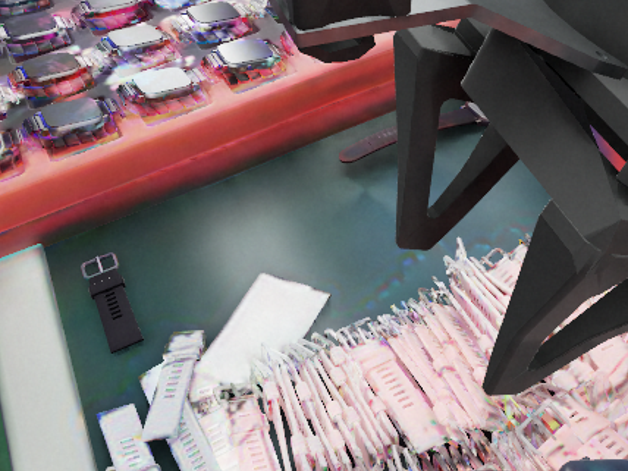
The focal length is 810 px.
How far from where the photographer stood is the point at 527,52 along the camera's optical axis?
0.643ft

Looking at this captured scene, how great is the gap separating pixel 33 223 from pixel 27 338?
99 mm

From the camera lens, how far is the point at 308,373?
0.49m

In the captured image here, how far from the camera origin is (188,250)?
2.031ft

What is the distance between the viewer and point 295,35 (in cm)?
16.2

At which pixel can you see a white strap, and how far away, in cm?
[137,465], 47.8 cm

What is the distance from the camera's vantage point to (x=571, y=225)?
6.99 inches

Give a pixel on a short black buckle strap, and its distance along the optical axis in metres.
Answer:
(113,295), 0.594 metres

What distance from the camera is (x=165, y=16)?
0.76m

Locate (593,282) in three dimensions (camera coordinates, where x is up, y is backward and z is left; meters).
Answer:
(-0.011, -0.180, -0.065)

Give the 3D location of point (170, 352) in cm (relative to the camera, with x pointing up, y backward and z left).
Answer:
(-7.4, -53.2, 8.7)

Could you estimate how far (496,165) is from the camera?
0.27m

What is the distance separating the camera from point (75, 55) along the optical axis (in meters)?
0.71
